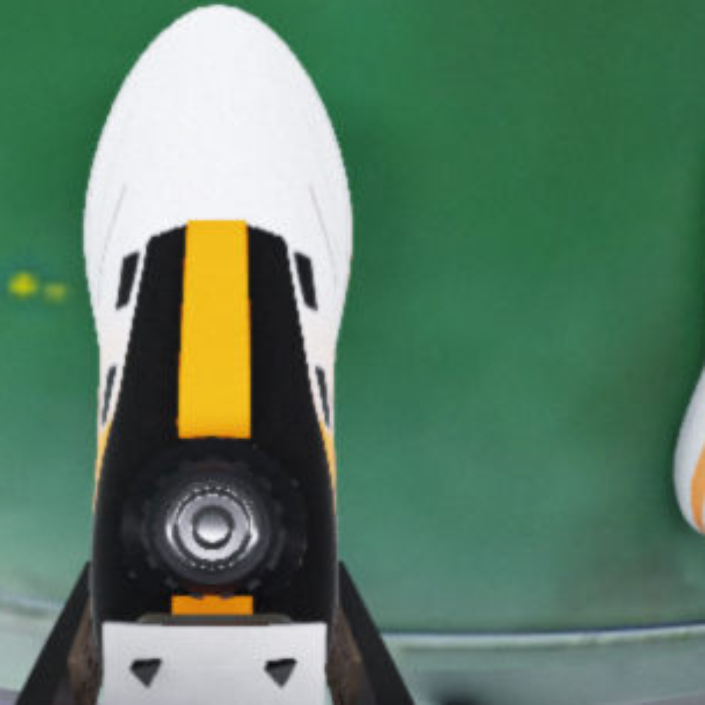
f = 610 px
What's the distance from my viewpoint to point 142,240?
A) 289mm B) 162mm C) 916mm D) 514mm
B
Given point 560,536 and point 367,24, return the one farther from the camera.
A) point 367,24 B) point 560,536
B
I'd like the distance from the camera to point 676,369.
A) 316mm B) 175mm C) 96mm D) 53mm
A
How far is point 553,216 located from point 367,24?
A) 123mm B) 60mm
A
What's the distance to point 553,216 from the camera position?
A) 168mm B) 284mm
B
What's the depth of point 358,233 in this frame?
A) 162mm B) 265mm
B
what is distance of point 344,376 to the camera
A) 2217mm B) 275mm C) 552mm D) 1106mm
B
